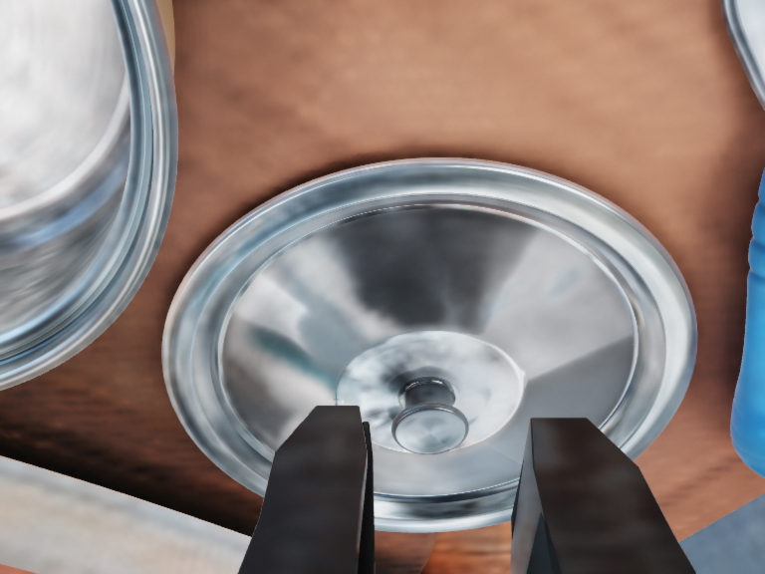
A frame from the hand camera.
Going 1 centimeter along the direction the fingers point: short of the spot at pixel (118, 408) still? Answer yes or no. -> yes
Gripper aimed at the spot at pixel (506, 561), within 5 centimeters? Answer yes or no. -> no
how far till the fingertips are even with the spot at pixel (149, 550)
I need it in centimeters. Number only. -> 1.2
By how much should the gripper move forward to bring its tips level with the spot at pixel (506, 561), in centimeters? Number only. -> 3.4
left or right to line up w/ the spot at pixel (118, 408)? -> left
